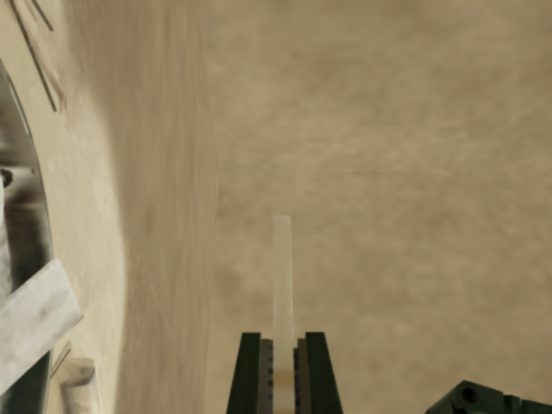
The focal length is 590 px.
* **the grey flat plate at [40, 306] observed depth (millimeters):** 316
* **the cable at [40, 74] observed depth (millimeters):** 1243
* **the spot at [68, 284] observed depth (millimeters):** 340
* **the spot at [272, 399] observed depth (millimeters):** 129
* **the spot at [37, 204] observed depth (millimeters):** 320
